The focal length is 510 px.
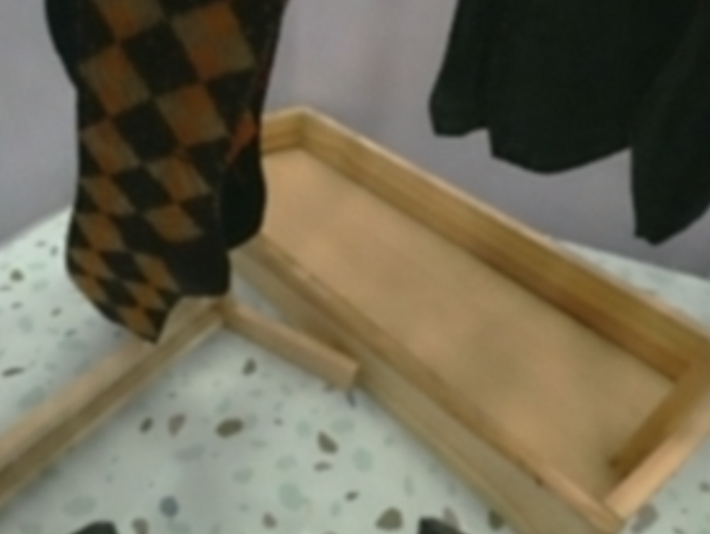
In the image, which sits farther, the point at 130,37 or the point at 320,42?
the point at 320,42

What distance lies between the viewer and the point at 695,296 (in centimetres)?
57.3

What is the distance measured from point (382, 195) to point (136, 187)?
425mm

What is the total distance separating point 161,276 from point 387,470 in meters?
0.194

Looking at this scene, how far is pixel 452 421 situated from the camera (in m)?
0.326

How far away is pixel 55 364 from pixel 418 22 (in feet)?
1.687

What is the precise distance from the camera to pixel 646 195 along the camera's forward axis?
0.259m

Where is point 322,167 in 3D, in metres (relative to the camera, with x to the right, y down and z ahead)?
(-0.055, -0.110, 0.694)

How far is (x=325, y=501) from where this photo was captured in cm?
30.5

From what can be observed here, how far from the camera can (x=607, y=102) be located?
314 millimetres

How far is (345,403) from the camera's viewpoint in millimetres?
378

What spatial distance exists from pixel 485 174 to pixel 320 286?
355mm

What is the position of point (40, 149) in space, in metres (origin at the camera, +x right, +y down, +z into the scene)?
(-0.335, -0.112, 0.532)

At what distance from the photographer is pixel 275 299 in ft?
1.467

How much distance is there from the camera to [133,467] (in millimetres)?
301

